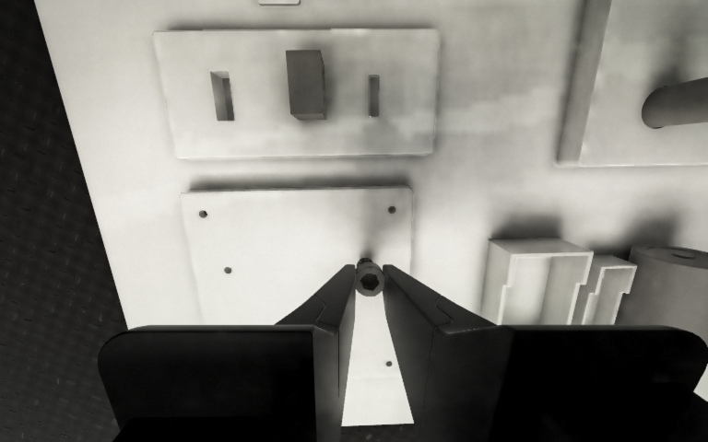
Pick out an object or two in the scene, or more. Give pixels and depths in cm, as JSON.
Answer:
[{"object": "grey peg", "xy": [677, 107], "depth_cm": 9.5}, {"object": "small grey bolt", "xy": [371, 270], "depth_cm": 10.0}, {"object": "grey block", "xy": [312, 86], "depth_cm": 9.0}]

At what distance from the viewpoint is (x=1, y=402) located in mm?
158

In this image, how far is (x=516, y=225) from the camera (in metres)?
0.132

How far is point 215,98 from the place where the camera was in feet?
0.348

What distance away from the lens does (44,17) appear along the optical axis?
0.103m

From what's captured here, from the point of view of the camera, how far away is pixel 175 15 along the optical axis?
104 millimetres

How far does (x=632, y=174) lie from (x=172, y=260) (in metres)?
0.243

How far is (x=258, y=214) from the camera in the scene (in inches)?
4.65

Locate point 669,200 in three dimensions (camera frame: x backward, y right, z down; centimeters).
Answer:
(-13.0, 16.7, -1.1)

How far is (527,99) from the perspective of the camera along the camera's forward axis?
4.58 inches

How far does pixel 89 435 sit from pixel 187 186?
193 millimetres

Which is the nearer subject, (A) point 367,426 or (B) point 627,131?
(B) point 627,131

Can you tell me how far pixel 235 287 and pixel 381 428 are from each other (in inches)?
5.65

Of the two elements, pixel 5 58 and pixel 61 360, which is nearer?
pixel 5 58

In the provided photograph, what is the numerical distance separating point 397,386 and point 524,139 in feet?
0.521

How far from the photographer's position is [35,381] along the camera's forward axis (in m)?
0.155

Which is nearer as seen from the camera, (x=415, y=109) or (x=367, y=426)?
(x=415, y=109)

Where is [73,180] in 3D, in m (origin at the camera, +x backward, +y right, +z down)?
(-0.125, -0.142, -0.021)
